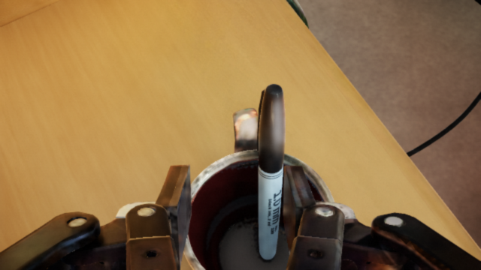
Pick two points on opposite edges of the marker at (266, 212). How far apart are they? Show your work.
True size: about 1.2 cm
Edges: (258, 212), (280, 212)
Apparent size = 280 - 258 = 22 px
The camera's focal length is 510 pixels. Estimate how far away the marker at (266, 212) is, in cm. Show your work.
Depth = focal length * true size / apparent size = 510 * 1.2 / 22 = 27.8 cm
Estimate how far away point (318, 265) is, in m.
0.112
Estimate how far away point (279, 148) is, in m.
0.231
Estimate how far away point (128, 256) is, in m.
0.115
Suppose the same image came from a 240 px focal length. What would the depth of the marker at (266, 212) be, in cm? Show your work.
Depth = focal length * true size / apparent size = 240 * 1.2 / 22 = 13.1 cm
